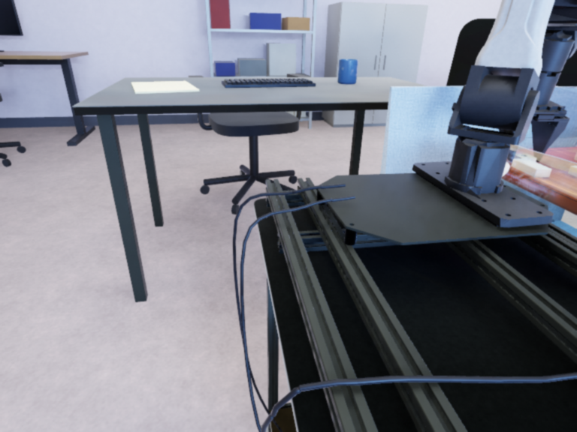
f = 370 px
Input: Looking at this photo, what's the depth of the point at (522,427)?
Output: 26.1 centimetres
Input: Looking at this photo, what's the depth of the computer keyboard at pixel (285,82)?
Output: 144.7 centimetres
Input: Looking at this photo, what's the depth of the desk mug at pixel (347,76)?
Output: 154.4 centimetres
